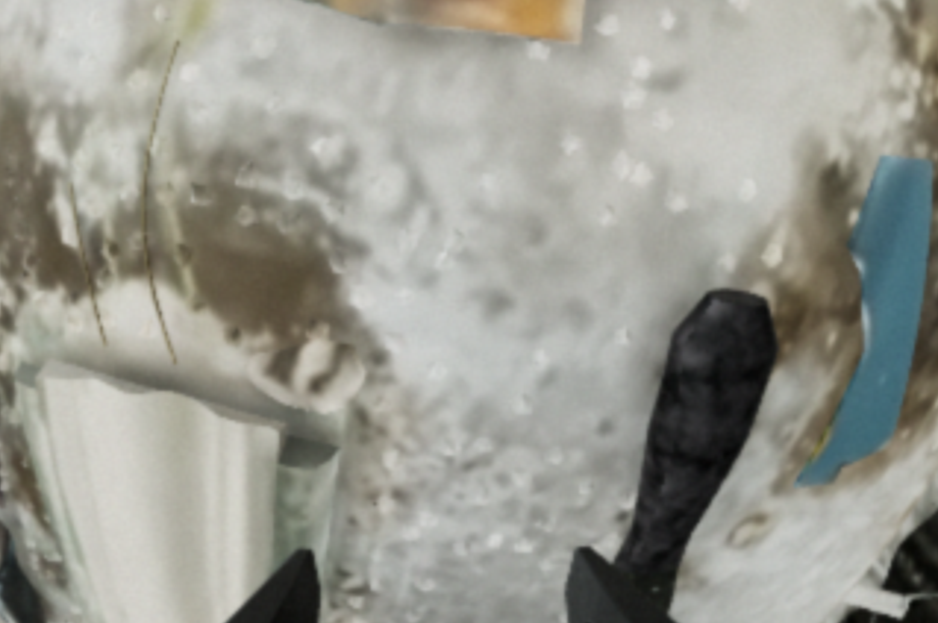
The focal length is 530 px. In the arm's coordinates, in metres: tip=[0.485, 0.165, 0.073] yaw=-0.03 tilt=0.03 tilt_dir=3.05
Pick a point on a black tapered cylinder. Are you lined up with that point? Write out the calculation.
Black tapered cylinder: at (710, 377)
Where the gripper would land: (443, 419)
Error right in the picture ~ 0.064 m
Error up in the picture ~ 0.026 m
Picture right, in the arm's axes = (cos(yaw), sin(yaw)) = (cos(-0.03), sin(-0.03)) = (1.000, -0.030)
Picture up, in the arm's axes = (-sin(yaw), cos(yaw)) = (0.030, 1.000)
Move = error right * picture right + error up * picture up = 0.064 * (1.000, -0.030) + 0.026 * (0.030, 1.000) = (0.065, 0.024) m
Target = tip + move = (0.485, 0.165) + (0.065, 0.024) = (0.550, 0.189) m
Length of the move = sqrt(0.065**2 + 0.024**2) = 0.069 m
Lined up (within 0.02 m)? 0.069 >= 0.02, so no
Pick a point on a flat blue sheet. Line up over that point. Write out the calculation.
Flat blue sheet: at (877, 380)
Where the gripper would land: (443, 419)
Error right in the picture ~ 0.152 m
Error up in the picture ~ 0.014 m
Picture right, in the arm's axes = (cos(yaw), sin(yaw)) = (cos(-0.03), sin(-0.03)) = (1.000, -0.030)
Picture up, in the arm's axes = (-sin(yaw), cos(yaw)) = (0.030, 1.000)
Move = error right * picture right + error up * picture up = 0.152 * (1.000, -0.030) + 0.014 * (0.030, 1.000) = (0.152, 0.009) m
Target = tip + move = (0.485, 0.165) + (0.152, 0.009) = (0.637, 0.174) m
Length of the move = sqrt(0.152**2 + 0.009**2) = 0.152 m
Lined up before the move (within 0.02 m)? 0.152 >= 0.02, so no
